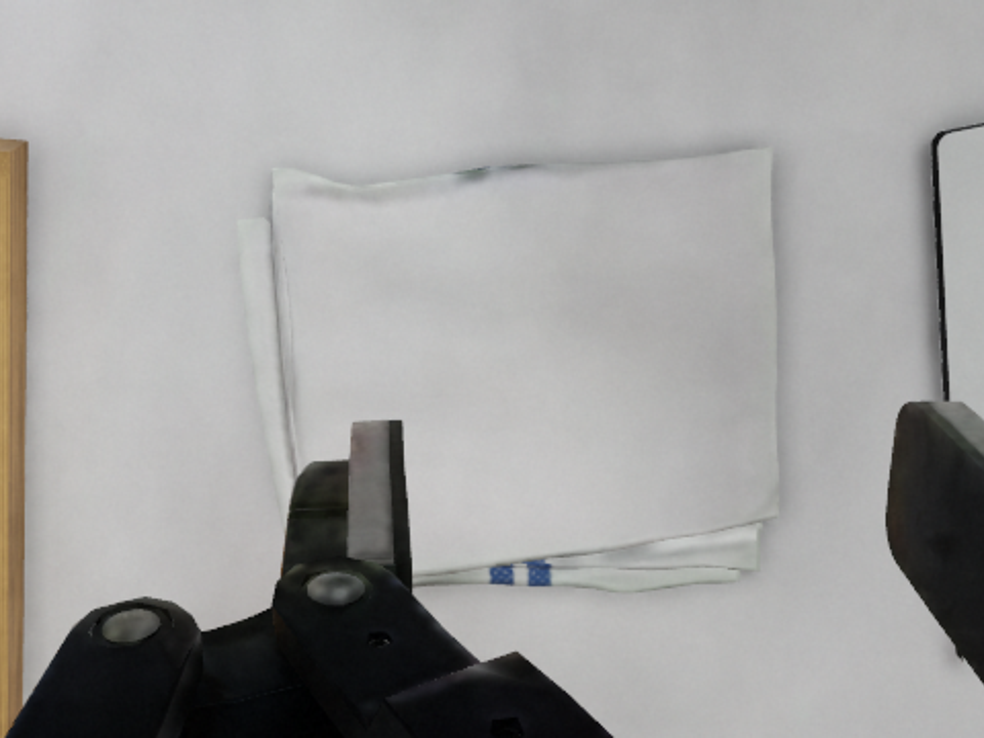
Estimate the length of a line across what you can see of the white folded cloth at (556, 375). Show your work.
True size ≈ 17.6 cm
Edges: (256, 389), (776, 365)
Apparent size = √((776 - 256)² + (389 - 365)²) = 521 px
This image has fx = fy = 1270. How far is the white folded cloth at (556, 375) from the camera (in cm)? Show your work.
Depth = focal length × true size / apparent size = 1270 × 17.6 / 521 = 42.9 cm
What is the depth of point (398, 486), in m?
0.140
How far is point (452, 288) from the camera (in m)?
0.417
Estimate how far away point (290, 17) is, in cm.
39.5
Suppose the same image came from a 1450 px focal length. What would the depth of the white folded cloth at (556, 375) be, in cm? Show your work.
Depth = focal length × true size / apparent size = 1450 × 17.6 / 521 = 49.0 cm
